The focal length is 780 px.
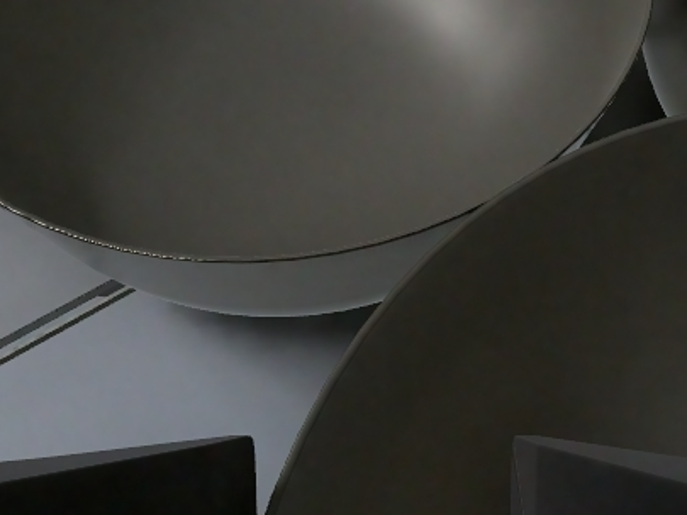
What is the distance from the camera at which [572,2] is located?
0.486 feet

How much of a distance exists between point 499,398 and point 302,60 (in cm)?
9.5

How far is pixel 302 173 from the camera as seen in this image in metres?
0.159

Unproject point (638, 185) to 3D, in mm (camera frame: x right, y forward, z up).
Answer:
(38, 96, 9)

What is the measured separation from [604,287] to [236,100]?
0.306ft

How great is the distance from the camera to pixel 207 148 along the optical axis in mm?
162

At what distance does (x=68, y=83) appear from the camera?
0.158 m

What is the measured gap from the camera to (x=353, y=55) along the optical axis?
0.174 meters

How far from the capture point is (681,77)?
0.428 feet

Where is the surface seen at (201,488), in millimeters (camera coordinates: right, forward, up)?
(-11, 63, -18)

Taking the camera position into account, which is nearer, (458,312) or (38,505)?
(38,505)

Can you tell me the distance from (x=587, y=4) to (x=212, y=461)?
0.385 ft

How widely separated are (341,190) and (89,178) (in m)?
0.047

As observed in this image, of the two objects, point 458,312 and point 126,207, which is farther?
point 126,207

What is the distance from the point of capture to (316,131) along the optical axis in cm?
16.5

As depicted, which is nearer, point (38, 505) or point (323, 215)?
point (38, 505)

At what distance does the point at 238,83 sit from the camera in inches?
6.76

